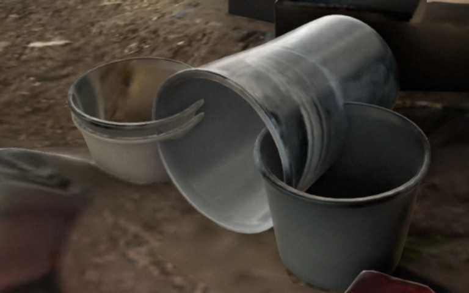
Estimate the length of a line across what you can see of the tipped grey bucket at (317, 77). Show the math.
Physical size ≈ 19.6 cm
Opposite edges: (180, 192), (356, 19)
Size in pixels = √((356 − 180)² + (192 − 19)²) = 247 px
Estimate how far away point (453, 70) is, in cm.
68.8
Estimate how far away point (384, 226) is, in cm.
50.1
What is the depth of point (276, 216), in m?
0.525
